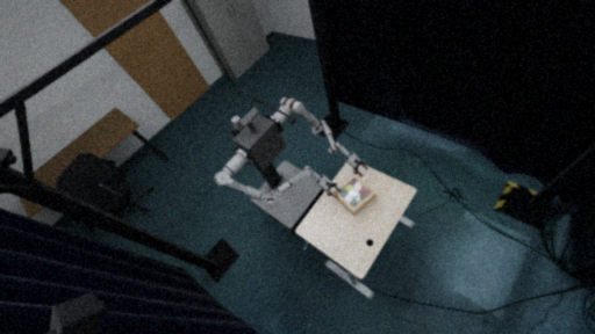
The light wooden tea box @ x=353, y=195 is less than 3.8 m from camera, true?
=> yes
Guess how far point x=307, y=198 is from the lens.
=> About 2.41 m from the camera.
the depth at point x=322, y=311?
=> The camera is 2.20 m from point x=322, y=311.
What's the distance from my viewpoint to point x=330, y=326?
=> 2.13 m, roughly.
Which one is more distant from the lens: point x=342, y=245 or point x=406, y=224?
=> Point x=406, y=224.
the depth at point x=574, y=190?
=> Its depth is about 2.07 m.
